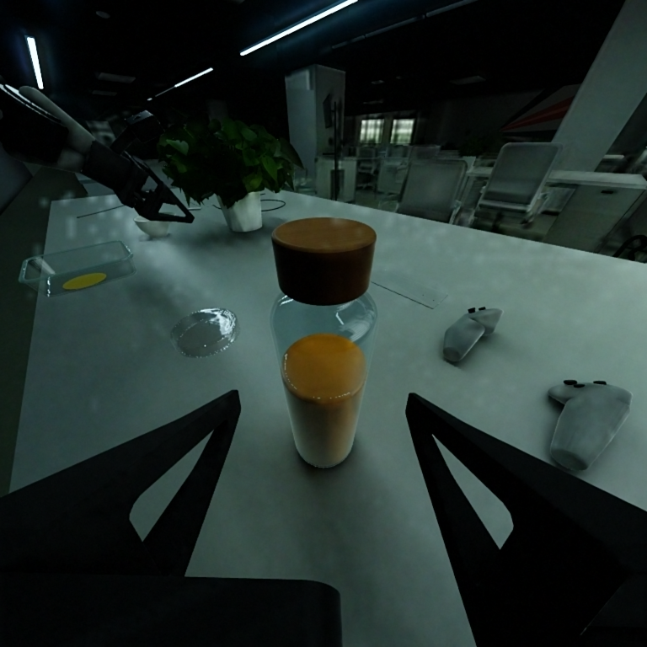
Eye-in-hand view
Identify whichever of the handheld controller near (609, 410) and the green plant near (224, 171) lies farther from the camera.
Answer: The green plant
I'd like the distance from the camera to the clear petri dish near (211, 336).
Answer: About 334 mm
Is pixel (286, 143) or the wooden bottle cap near (329, 257) the nearer one?
Answer: The wooden bottle cap near (329, 257)
